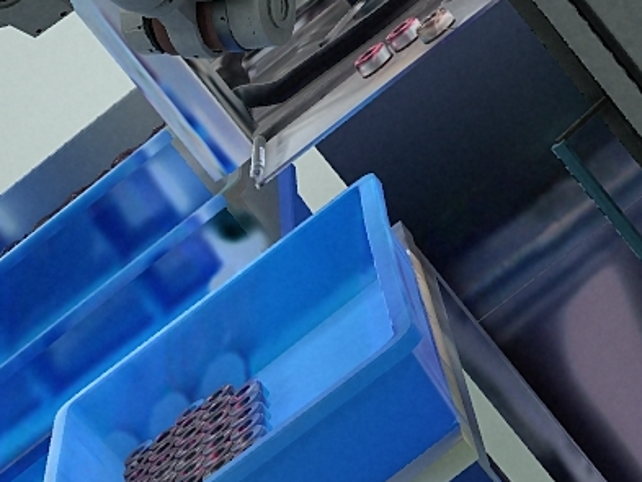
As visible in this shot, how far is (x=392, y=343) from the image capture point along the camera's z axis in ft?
6.683

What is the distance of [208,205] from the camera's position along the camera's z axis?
276.3 cm

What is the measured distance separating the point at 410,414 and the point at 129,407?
0.581 metres

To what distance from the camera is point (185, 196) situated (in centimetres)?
277.6

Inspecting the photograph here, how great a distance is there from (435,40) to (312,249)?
0.217 meters

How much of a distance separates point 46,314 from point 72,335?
3.3 cm

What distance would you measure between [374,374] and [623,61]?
0.458 meters

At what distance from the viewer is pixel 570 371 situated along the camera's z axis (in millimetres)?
2765

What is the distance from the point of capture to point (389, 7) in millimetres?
2695

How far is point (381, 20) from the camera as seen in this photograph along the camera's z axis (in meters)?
2.697

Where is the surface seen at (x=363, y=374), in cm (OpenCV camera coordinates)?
(3.0, 9.5, 203.6)

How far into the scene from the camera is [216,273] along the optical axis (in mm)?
2796

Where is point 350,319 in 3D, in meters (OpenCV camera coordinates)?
(0.026, 0.069, 2.521)

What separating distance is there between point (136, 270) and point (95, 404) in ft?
0.720

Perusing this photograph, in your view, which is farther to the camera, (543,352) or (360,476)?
(543,352)

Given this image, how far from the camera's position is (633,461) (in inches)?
109.78

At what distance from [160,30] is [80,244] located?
524 millimetres

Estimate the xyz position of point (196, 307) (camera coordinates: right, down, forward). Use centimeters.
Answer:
(-11.2, 6.0, 257.7)

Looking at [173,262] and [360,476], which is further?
[173,262]

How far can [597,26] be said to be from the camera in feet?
5.384
